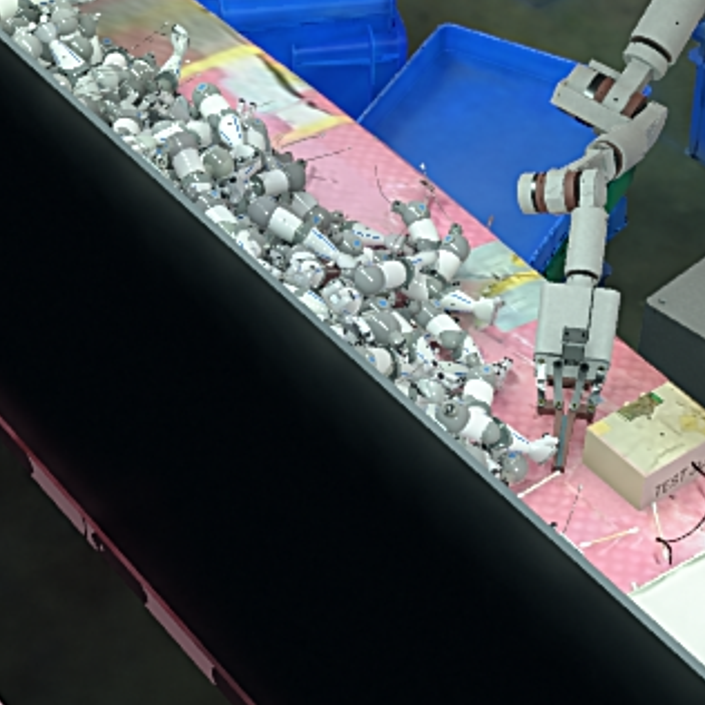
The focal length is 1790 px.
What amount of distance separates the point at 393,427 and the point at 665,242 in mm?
2166

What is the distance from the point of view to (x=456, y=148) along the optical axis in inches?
109.80

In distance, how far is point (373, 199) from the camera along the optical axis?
2.261m

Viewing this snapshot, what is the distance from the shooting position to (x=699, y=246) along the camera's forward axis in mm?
3293

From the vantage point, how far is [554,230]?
8.457 feet

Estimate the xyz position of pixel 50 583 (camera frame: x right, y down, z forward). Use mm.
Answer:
(-446, 342, 2669)

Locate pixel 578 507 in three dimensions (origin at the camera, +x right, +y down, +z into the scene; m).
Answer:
(0.238, 0.163, 1.870)

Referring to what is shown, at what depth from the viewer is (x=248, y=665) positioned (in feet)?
5.399

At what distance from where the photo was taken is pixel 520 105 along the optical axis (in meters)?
2.864

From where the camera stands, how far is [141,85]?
2218 millimetres

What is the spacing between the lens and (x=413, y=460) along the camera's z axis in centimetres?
121.7

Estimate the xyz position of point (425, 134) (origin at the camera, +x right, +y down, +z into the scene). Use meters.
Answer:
(0.114, -0.337, 2.813)

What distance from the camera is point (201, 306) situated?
1.404m
